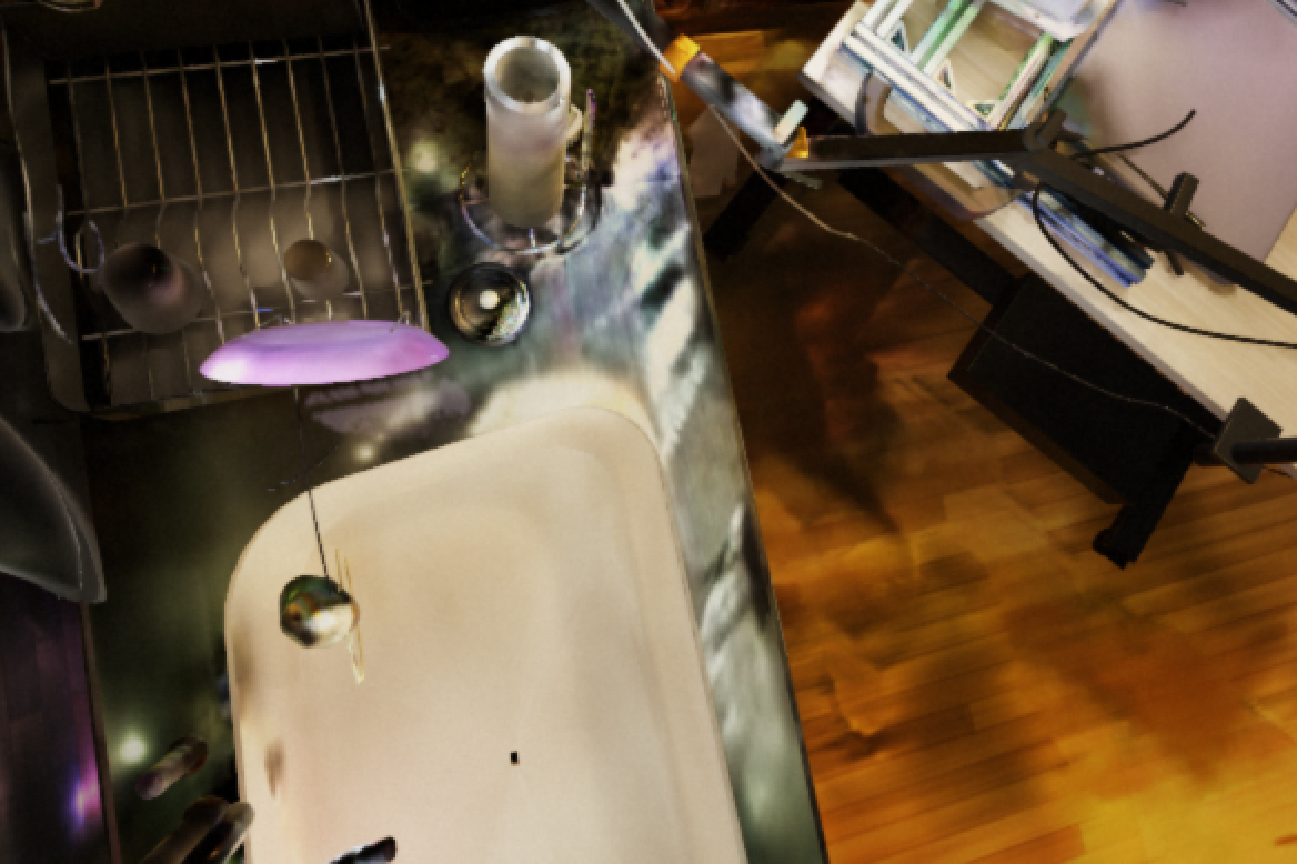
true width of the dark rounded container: 6.4 centimeters
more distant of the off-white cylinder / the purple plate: the off-white cylinder
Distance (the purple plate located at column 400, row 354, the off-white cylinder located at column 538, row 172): 21.2 centimeters
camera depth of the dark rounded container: 76.3 centimeters
